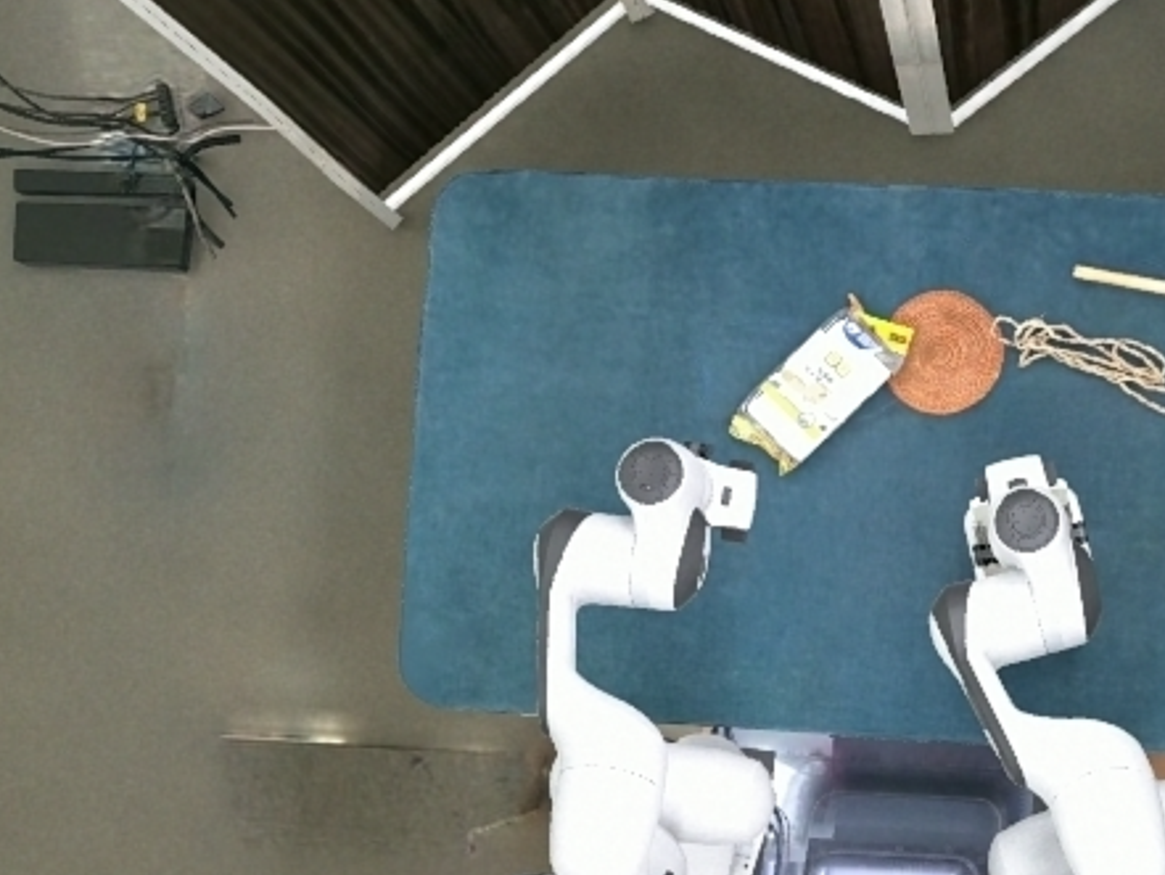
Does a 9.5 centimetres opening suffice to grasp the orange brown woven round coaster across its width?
Nope
